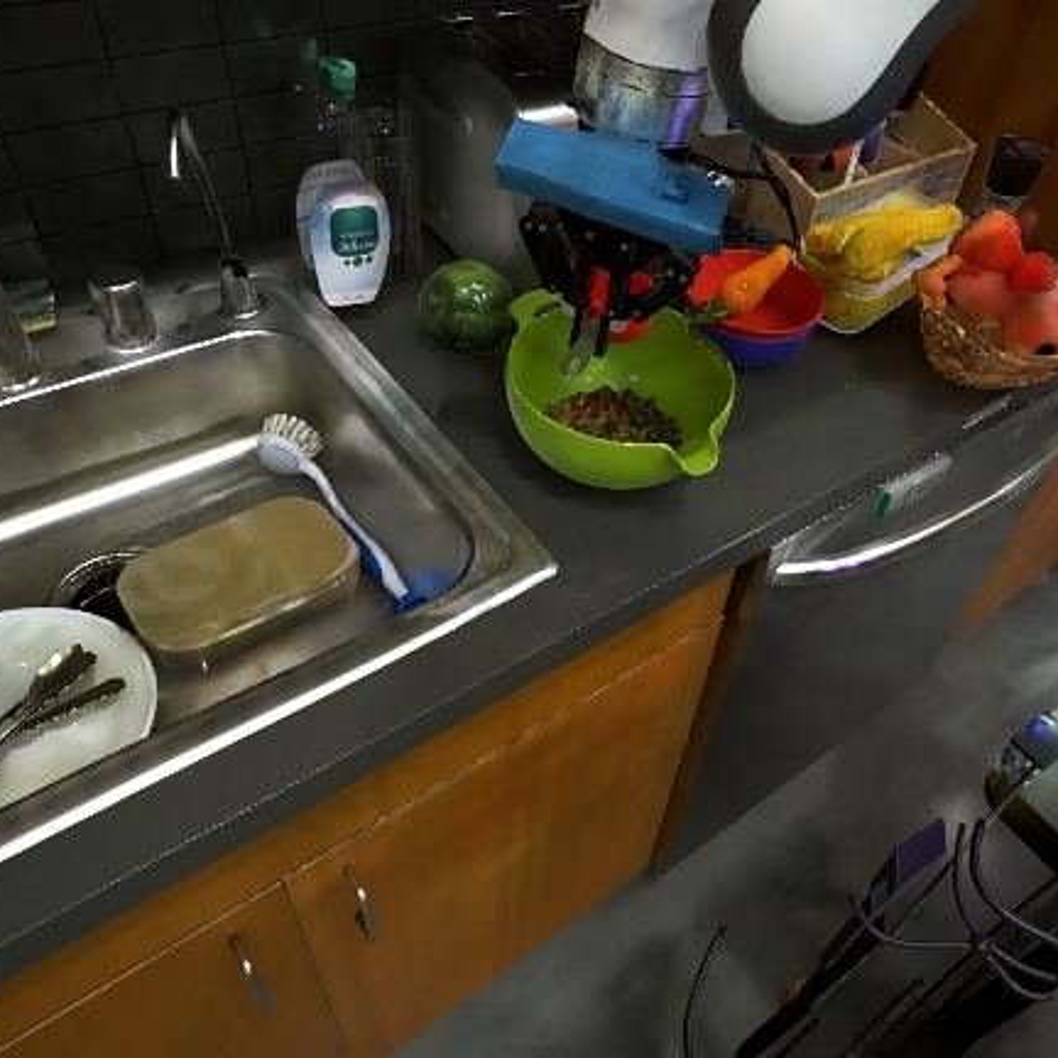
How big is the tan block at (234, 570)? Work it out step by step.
Real size ≈ 20.3 cm
Edge pixels: (118, 629), (349, 513)
Size in pixels = √((349 - 118)² + (629 - 513)²) = 258 px
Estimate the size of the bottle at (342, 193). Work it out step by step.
Real size ≈ 20.1 cm
Edge pixels: (342, 101), (342, 320)
Size in pixels = 320 - 101 = 219 px
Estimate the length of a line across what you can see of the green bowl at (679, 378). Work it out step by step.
Real size ≈ 18.8 cm
Edge pixels: (505, 378), (729, 410)
Size in pixels = √((729 - 505)² + (410 - 378)²) = 226 px
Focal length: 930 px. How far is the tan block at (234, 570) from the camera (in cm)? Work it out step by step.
Distance from the camera = focal length × real size / size in pixels = 930 × 20.3 / 258 = 73.2 cm
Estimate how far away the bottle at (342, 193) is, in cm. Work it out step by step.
Distance from the camera = focal length × real size / size in pixels = 930 × 20.1 / 219 = 85.4 cm
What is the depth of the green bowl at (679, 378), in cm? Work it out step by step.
Distance from the camera = focal length × real size / size in pixels = 930 × 18.8 / 226 = 77.4 cm
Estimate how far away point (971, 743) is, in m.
1.671
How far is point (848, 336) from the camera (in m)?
0.980
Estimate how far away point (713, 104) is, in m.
0.560
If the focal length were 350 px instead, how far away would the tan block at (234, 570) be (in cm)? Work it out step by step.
Distance from the camera = focal length × real size / size in pixels = 350 × 20.3 / 258 = 27.5 cm
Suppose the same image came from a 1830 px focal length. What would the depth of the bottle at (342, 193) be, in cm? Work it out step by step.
Distance from the camera = focal length × real size / size in pixels = 1830 × 20.1 / 219 = 168.0 cm
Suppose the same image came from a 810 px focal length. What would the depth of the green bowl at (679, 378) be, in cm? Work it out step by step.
Distance from the camera = focal length × real size / size in pixels = 810 × 18.8 / 226 = 67.4 cm
